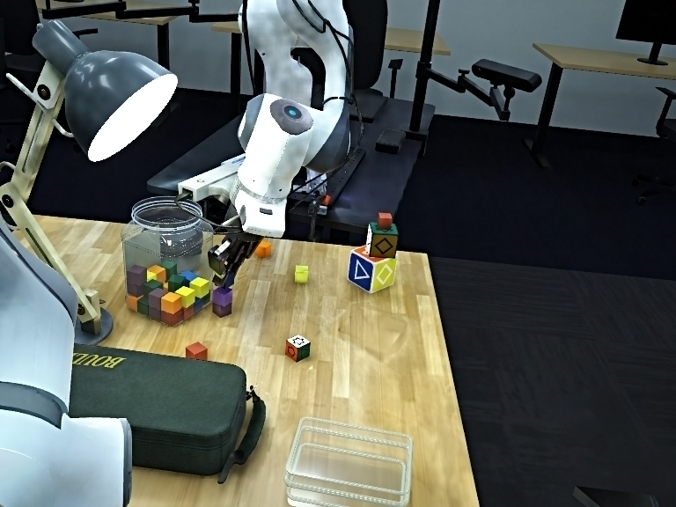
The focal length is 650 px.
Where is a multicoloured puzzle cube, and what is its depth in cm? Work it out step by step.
Pixel: (385, 247)
Edges: (381, 257), (383, 229)
Apparent span = sqrt((383 - 381)^2 + (257 - 229)^2) = 28 px
True span ≈ 5.7 cm
Distance from the camera = focal length * true span / apparent span = 650 * 5.7 / 28 = 132.3 cm
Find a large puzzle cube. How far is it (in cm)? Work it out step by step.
Pixel: (362, 272)
Edges: (348, 266), (395, 273)
Apparent span = sqrt((395 - 348)^2 + (273 - 266)^2) = 48 px
True span ≈ 9.6 cm
Distance from the camera = focal length * true span / apparent span = 650 * 9.6 / 48 = 130.0 cm
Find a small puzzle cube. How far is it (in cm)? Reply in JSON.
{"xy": [301, 351], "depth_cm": 108.7}
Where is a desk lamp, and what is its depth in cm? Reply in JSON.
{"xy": [72, 73], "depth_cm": 81.2}
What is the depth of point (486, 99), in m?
1.671
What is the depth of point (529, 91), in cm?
134.8
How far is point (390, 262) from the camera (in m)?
1.317
